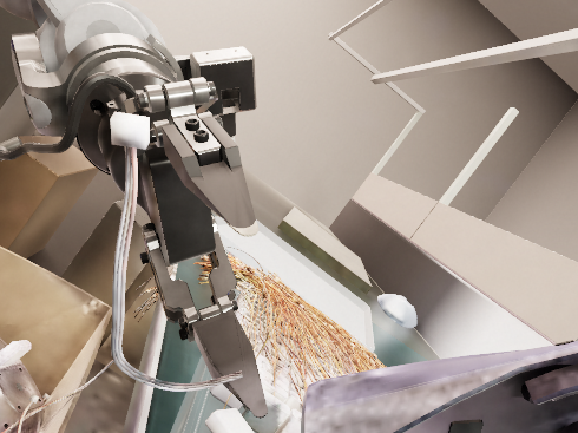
Q1. Which is further off, the point at (250, 373) or the point at (143, 405)?
A1. the point at (143, 405)

Q2. Which is further off, the point at (381, 274) or the point at (431, 304)?
A2. the point at (381, 274)

Q3. Which is further off, the point at (386, 282) or the point at (96, 34)?
A3. the point at (386, 282)

Q4. Can you estimate how far the point at (96, 34) is from the point at (381, 274)? (Unit: centimeters)
A4. 183.7 cm

Q5. What's the depth of the point at (508, 392) in this frame? (Unit: centimeters)
A5. 14.0 cm

Q6. In three-dimensional space, how far apart are the point at (250, 373) and the point at (143, 405)? (Unit: centimeters)
A6. 17.7 cm

Q7. What's the 3D distance the point at (386, 282) to the point at (431, 304)? (Unit: centimeters)
A7. 36.9 cm

